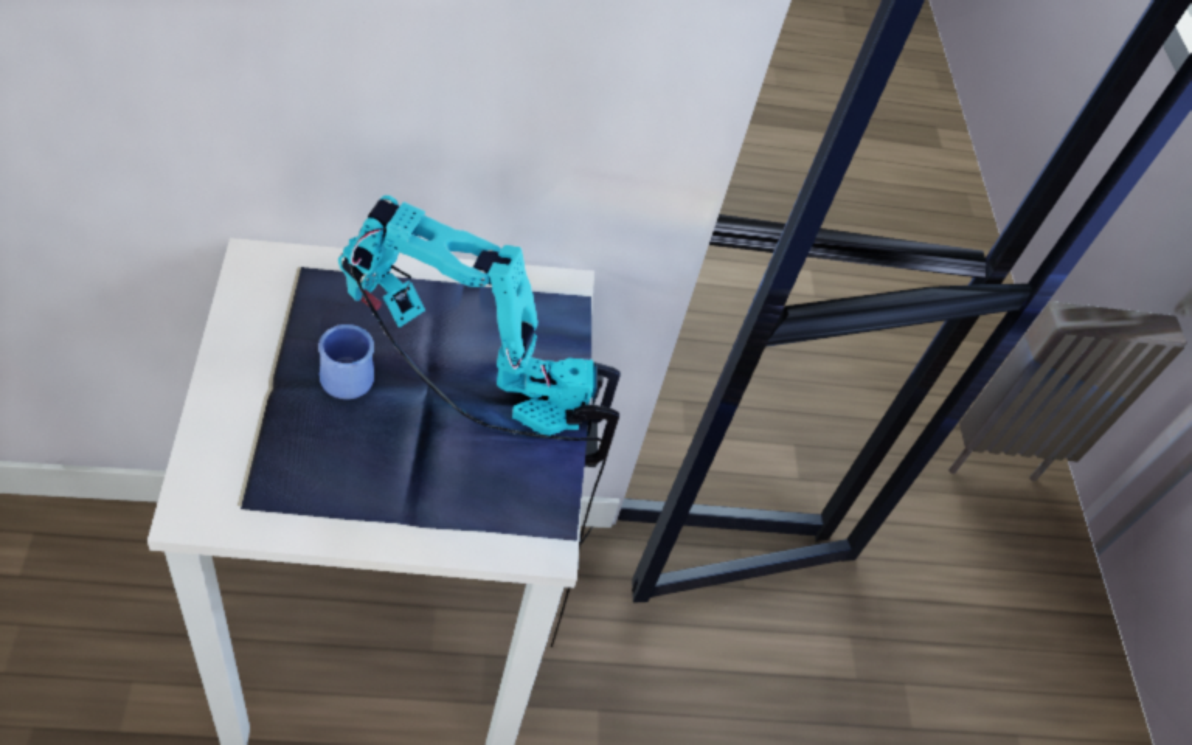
The estimated length of the blue pot is 0.09 m.
The span of the blue pot from edge to edge is 0.06 m.
